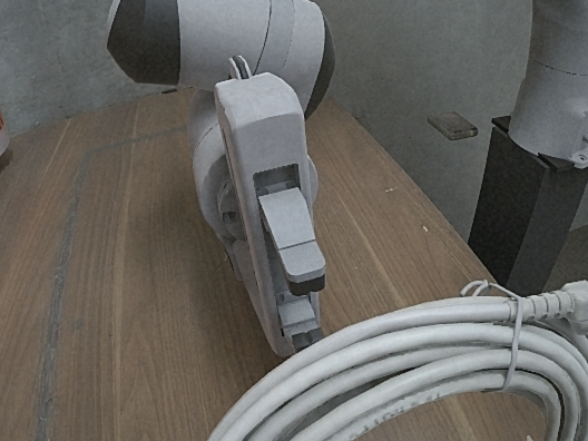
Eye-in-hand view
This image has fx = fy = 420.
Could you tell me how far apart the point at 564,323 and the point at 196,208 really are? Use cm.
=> ~49 cm.
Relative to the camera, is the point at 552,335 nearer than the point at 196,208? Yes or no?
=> Yes.
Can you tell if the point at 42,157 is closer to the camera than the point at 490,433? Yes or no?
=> No.
